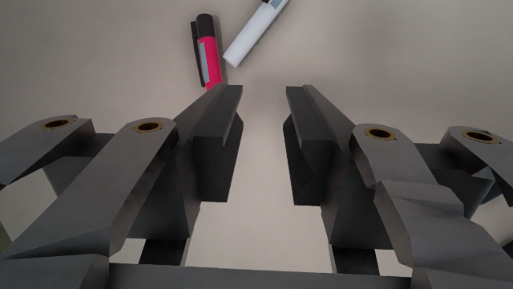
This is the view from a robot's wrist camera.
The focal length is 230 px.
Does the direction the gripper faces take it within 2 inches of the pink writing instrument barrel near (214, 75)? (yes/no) yes
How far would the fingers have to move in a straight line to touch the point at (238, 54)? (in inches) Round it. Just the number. 2
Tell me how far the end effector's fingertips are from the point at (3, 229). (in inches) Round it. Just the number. 17
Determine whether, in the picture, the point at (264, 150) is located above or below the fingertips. below
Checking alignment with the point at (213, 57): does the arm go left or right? left
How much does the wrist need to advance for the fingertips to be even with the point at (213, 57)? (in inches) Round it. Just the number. 2
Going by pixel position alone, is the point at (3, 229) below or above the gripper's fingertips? below
